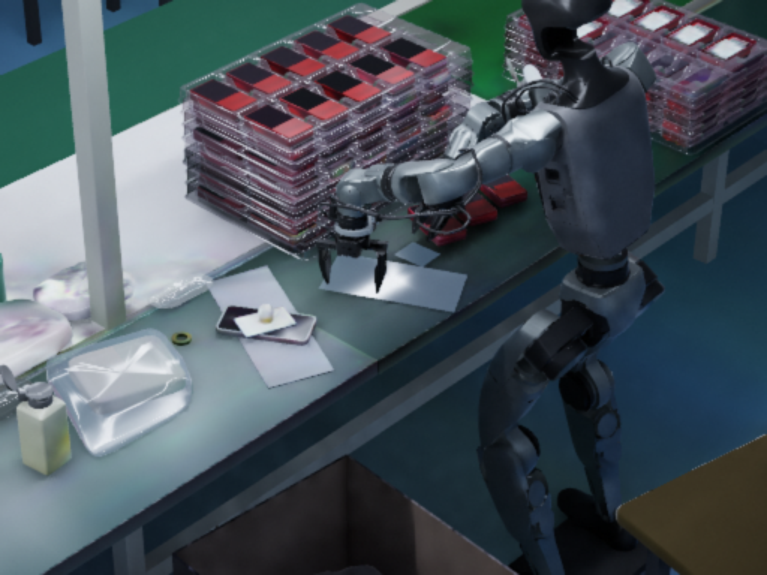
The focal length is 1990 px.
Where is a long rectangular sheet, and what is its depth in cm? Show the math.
Pixel: (280, 361)
Edge pixels: (253, 363), (318, 345)
Size in the image = √((318 − 253)² + (363 − 345)²) = 67 px
Real size ≈ 11.4 cm
Depth = focal length × real size ÷ size in the image = 1990 × 11.4 ÷ 67 = 338.6 cm
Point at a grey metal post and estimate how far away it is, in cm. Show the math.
Pixel: (95, 95)
Edge pixels: (76, 166), (113, 163)
Size in the image = √((113 − 76)² + (166 − 163)²) = 37 px
Real size ≈ 5.8 cm
Depth = focal length × real size ÷ size in the image = 1990 × 5.8 ÷ 37 = 311.9 cm
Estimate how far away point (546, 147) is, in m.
3.196
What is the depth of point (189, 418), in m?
3.094
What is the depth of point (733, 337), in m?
4.572
